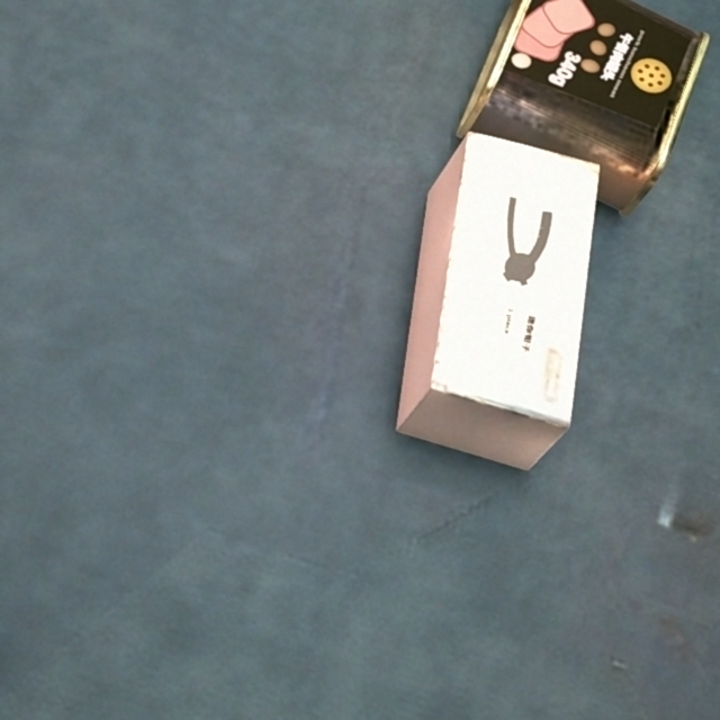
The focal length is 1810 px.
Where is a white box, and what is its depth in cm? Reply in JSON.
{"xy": [464, 345], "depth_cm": 74.6}
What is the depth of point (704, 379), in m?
0.837
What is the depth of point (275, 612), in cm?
73.6
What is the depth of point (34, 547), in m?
0.720
